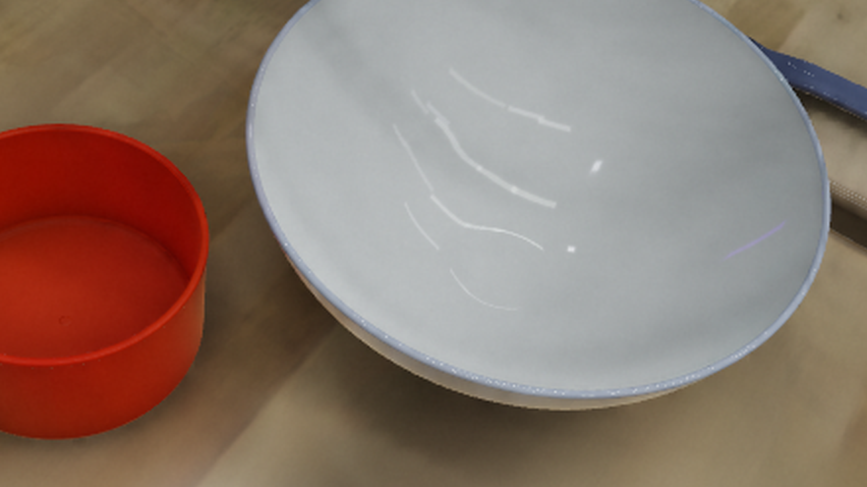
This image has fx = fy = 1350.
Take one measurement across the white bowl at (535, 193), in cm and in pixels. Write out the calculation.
Real span ≈ 17.5 cm
Opposite edges: (245, 122), (825, 248)
Apparent span = √((825 − 245)² + (248 − 122)²) = 594 px
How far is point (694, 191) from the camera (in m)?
0.449
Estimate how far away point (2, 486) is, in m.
0.394
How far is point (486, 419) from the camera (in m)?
0.432
